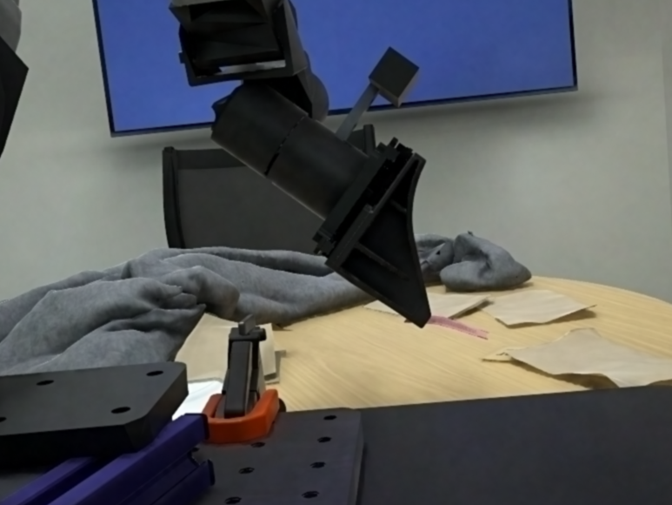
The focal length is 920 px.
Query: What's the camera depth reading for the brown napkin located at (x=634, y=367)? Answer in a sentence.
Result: The brown napkin located at (x=634, y=367) is at a depth of 78.6cm.
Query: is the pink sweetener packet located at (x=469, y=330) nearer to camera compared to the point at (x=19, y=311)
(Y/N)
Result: Y.
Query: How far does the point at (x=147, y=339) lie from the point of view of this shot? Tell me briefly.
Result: Measured from the camera, the point at (x=147, y=339) is 93.1cm away.
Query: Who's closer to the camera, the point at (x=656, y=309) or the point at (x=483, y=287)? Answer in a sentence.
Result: Looking at the point at (x=656, y=309) and the point at (x=483, y=287), what sits nearer the lens is the point at (x=656, y=309).
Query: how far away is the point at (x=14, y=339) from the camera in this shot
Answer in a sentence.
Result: The camera sees the point at (x=14, y=339) at a depth of 96.9cm.
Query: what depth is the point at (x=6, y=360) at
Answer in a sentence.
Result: The z-distance from the camera to the point at (x=6, y=360) is 95.5cm.
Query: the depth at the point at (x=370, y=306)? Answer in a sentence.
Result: The distance from the camera to the point at (x=370, y=306) is 116.2cm.
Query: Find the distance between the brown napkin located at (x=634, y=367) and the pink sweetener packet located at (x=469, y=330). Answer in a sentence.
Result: The 3D distance between the brown napkin located at (x=634, y=367) and the pink sweetener packet located at (x=469, y=330) comes to 20.4cm.
